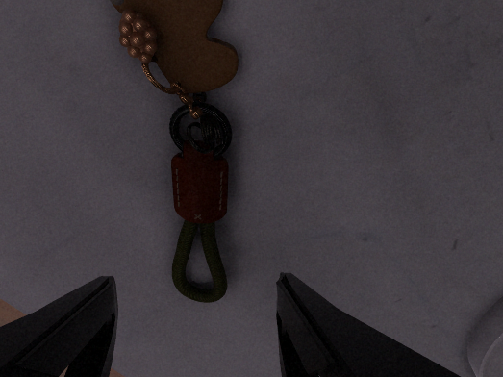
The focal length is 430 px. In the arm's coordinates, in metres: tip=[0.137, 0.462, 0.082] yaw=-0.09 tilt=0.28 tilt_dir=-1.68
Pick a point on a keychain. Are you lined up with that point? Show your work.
Keychain: at (181, 17)
Going straight down, the gripper lands at: (207, 174)
Error right in the image ≈ -0.008 m
Error up in the image ≈ 0.064 m
Image right, in the arm's axes = (cos(yaw), sin(yaw)) = (cos(-0.09), sin(-0.09)) = (0.996, -0.090)
Image up, in the arm's axes = (-sin(yaw), cos(yaw)) = (0.090, 0.996)
Move = error right × image right + error up × image up = -0.008 × (0.996, -0.090) + 0.064 × (0.090, 0.996) = (-0.002, 0.064) m
Target = tip + move = (0.137, 0.462) + (-0.002, 0.064) = (0.135, 0.526) m
Length of the move = √((-0.002)² + 0.064²) = 0.064 m
Lined up (within 0.02 m)? 0.064 ≥ 0.02, so no
